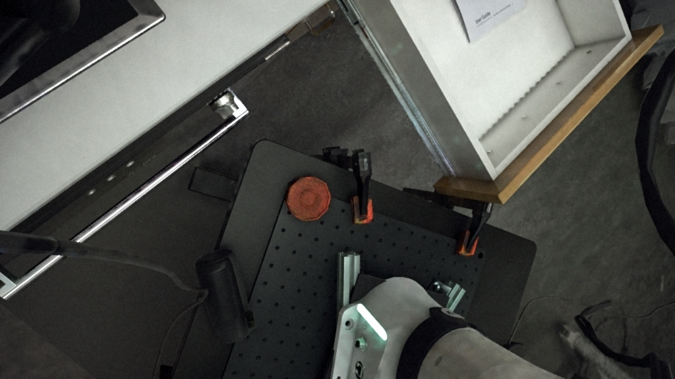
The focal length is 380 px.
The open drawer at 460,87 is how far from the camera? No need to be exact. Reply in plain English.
The open drawer at 460,87 sits 65 cm from the camera.
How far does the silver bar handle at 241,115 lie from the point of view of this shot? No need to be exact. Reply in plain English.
In this image, the depth of the silver bar handle at 241,115 is roughly 64 cm.
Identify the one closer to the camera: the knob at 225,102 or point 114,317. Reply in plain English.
Of the knob at 225,102 and point 114,317, the shallower in depth is the knob at 225,102.
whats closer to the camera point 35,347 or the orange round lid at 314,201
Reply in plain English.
Depth-wise, of point 35,347 and the orange round lid at 314,201, the nearer is the orange round lid at 314,201.
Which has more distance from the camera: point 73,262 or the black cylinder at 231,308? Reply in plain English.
Of the black cylinder at 231,308 and point 73,262, the more remote from the camera is point 73,262.
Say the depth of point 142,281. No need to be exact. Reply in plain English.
The distance from the camera to point 142,281 is 114 cm.
